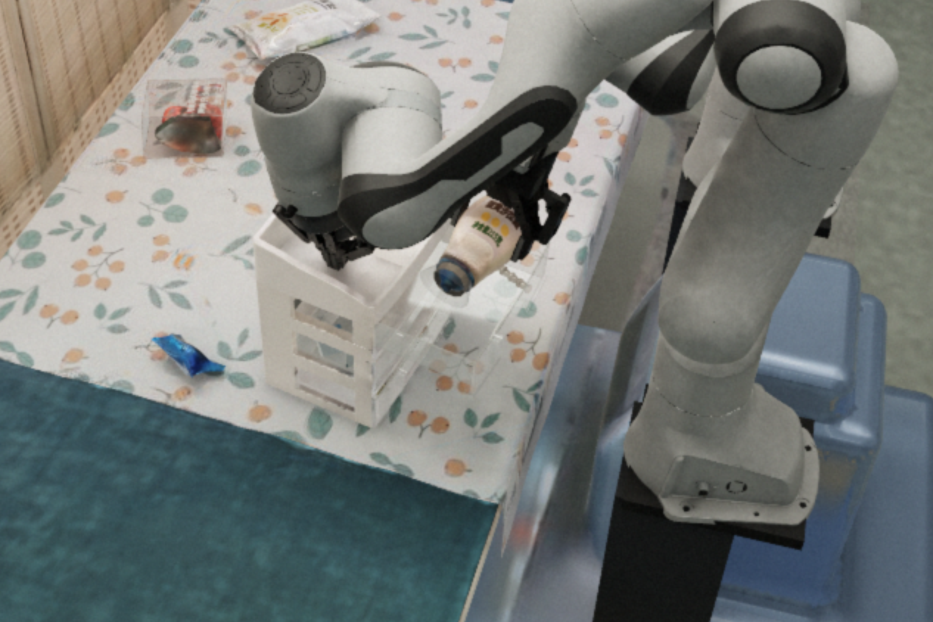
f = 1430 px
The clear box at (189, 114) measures 0.4 ft across.
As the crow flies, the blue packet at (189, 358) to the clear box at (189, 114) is 1.3 ft.
